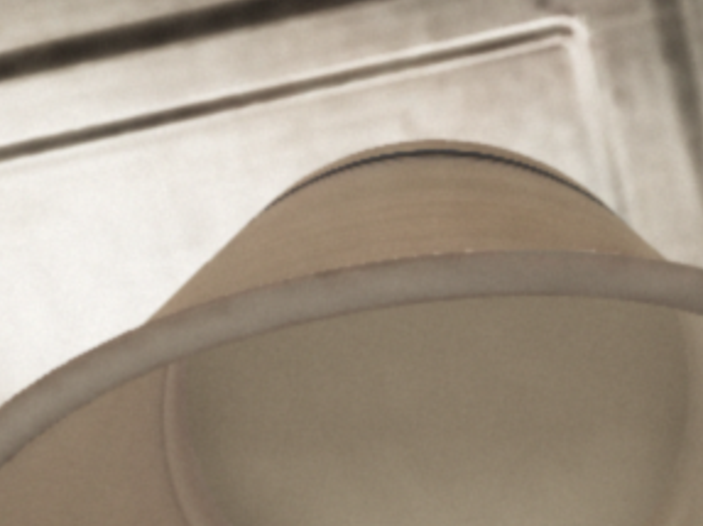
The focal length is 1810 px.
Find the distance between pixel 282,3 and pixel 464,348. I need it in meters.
About 0.101 meters apart.
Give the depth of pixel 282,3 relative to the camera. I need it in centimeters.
Close to 27.6 centimeters.
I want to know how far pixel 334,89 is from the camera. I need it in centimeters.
27.8 centimeters, roughly.
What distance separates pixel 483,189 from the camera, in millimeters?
150 millimeters.
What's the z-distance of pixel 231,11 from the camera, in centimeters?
Its depth is about 27.7 centimeters.
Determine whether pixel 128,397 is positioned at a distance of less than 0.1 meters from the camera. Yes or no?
no
